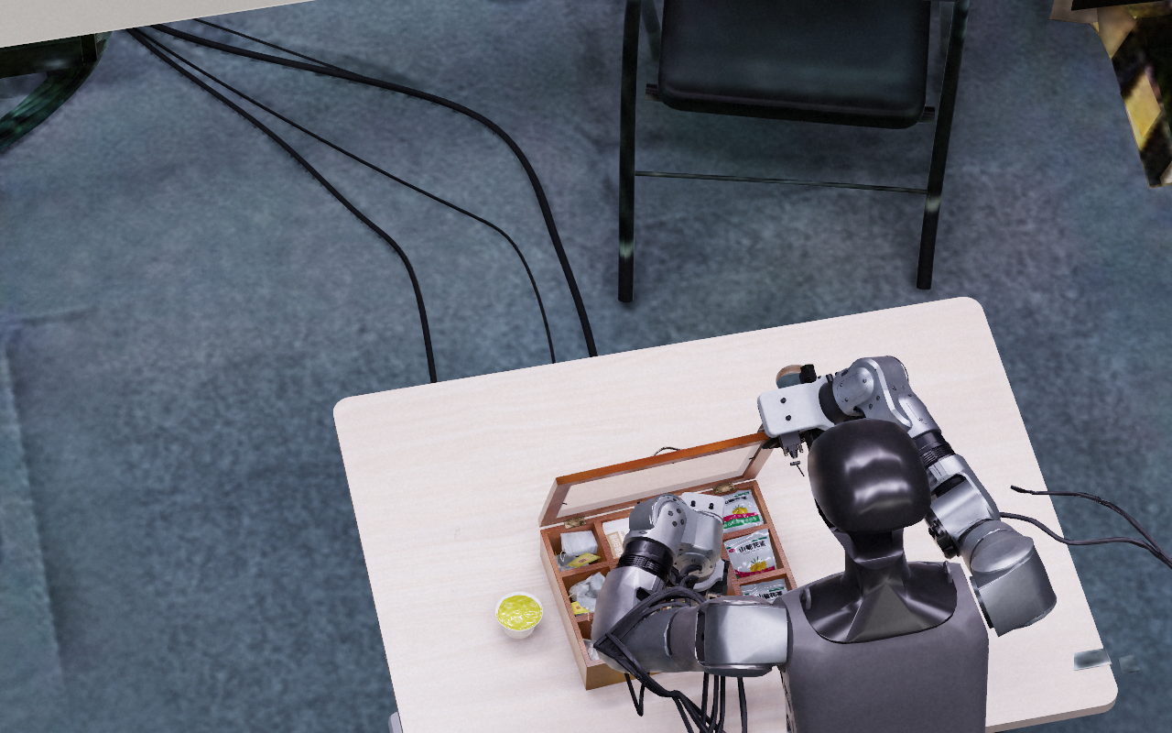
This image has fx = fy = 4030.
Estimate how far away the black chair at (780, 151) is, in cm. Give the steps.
Physical size ≈ 45.9 cm
Edge pixels: (620, 151), (947, 151)
Apparent size = 947 - 620 = 327 px
Depth = focal length · physical size / apparent size = 4030 · 45.9 / 327 = 565.7 cm
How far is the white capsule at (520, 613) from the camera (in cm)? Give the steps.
Physical size ≈ 5.1 cm
Edge pixels: (507, 594), (532, 631)
Apparent size = √((532 - 507)² + (631 - 594)²) = 45 px
Depth = focal length · physical size / apparent size = 4030 · 5.1 / 45 = 456.7 cm
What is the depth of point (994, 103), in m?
5.884
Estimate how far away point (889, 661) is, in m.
4.018
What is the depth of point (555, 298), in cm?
565.3
